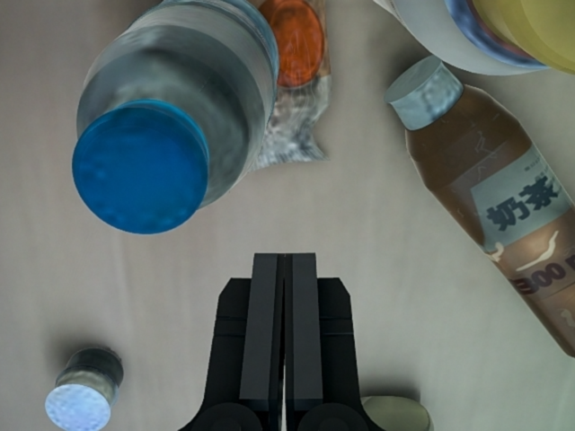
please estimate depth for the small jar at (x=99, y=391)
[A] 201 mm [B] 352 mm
B
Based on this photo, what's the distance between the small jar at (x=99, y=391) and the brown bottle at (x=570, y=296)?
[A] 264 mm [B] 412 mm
A
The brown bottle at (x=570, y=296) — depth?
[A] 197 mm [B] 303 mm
B
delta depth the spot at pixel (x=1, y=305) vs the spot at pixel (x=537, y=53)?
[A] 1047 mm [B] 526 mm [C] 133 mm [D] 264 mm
D
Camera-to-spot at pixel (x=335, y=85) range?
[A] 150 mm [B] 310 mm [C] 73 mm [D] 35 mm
B
